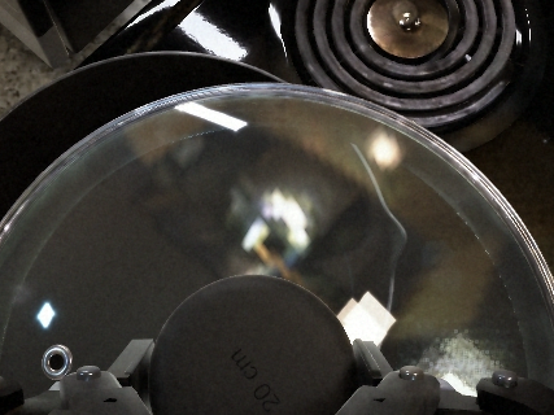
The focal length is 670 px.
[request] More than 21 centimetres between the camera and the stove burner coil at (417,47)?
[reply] yep
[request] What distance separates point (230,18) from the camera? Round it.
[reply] around 45 centimetres
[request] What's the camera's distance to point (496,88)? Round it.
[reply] around 42 centimetres
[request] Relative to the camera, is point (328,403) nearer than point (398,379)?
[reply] nope
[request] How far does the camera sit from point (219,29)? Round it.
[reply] around 45 centimetres
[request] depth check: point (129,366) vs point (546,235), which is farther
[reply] point (546,235)
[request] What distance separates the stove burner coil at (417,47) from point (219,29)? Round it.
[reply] around 13 centimetres
